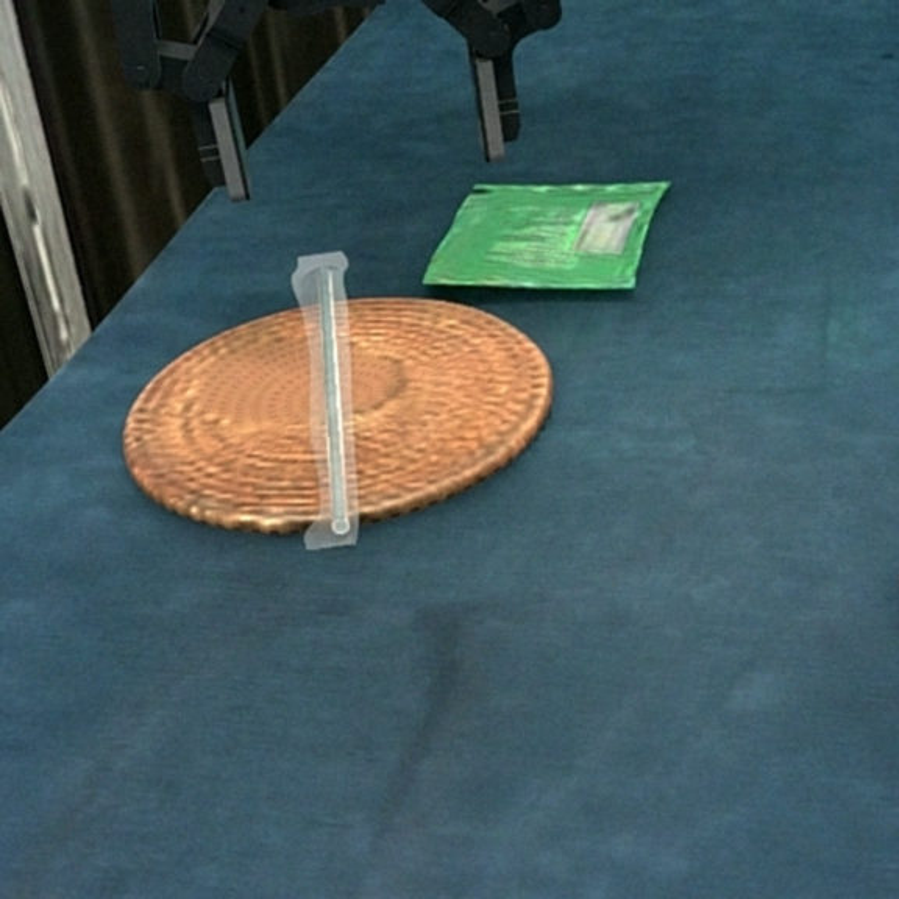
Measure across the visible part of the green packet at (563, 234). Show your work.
Actual size ~ 8.4 cm
Edges: (446, 234), (644, 234)
Size in the image = 644 - 446 = 198 px
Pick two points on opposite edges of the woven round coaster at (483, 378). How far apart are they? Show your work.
Actual size ~ 7.2 cm
Edges: (352, 412), (550, 403)
Size in the image = sqrt((550 - 352)**2 + (412 - 403)**2) = 198 px
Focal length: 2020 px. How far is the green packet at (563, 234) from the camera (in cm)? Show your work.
Distance from the camera = focal length * actual size / size in the image = 2020 * 8.4 / 198 = 85.7 cm
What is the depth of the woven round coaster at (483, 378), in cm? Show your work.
Distance from the camera = focal length * actual size / size in the image = 2020 * 7.2 / 198 = 73.5 cm
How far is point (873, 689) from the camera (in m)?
0.581
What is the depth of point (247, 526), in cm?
67.5
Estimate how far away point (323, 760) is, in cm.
57.7
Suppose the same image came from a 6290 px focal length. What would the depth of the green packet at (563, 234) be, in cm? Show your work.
Distance from the camera = focal length * actual size / size in the image = 6290 * 8.4 / 198 = 266.8 cm
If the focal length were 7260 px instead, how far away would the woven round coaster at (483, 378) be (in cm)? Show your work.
Distance from the camera = focal length * actual size / size in the image = 7260 * 7.2 / 198 = 264.0 cm
